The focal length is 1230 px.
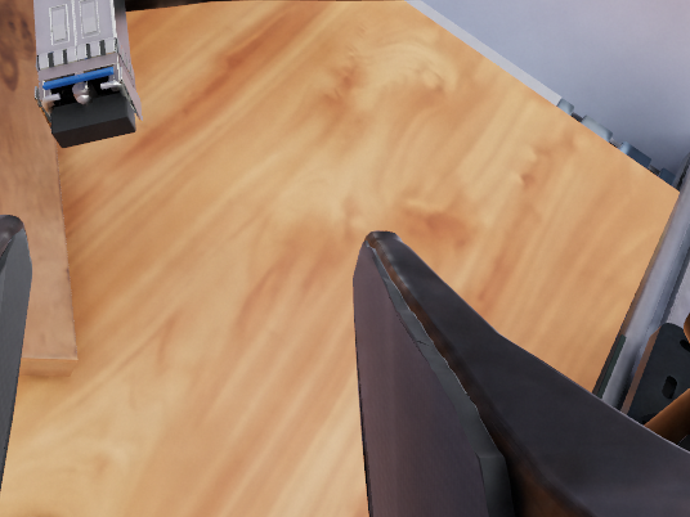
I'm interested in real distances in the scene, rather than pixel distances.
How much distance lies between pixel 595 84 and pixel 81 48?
707 mm

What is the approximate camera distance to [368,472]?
0.470 feet

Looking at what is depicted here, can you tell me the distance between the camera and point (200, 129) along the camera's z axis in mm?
640

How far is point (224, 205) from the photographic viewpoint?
2.019ft

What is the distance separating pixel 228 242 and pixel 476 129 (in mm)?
204

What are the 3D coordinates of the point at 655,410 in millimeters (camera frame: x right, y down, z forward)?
(152, 74, 624)

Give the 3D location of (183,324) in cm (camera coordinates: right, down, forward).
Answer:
(-7.4, 3.0, 56.1)

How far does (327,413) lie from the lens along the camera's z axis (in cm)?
56.6

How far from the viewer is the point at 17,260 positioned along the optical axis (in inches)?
5.40

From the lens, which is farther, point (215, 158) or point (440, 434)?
point (215, 158)

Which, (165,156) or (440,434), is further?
(165,156)

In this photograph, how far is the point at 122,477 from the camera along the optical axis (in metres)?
0.50

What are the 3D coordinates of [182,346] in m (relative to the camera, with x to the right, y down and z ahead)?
(-0.074, 0.040, 0.553)

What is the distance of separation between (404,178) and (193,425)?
0.708 feet

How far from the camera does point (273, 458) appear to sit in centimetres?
53.9

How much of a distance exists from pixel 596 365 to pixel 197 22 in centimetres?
28.8

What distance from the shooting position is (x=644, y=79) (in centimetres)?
83.7

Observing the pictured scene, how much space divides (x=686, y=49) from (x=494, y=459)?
2.517ft

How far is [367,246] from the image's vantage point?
0.14 meters

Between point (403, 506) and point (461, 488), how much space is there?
0.083ft
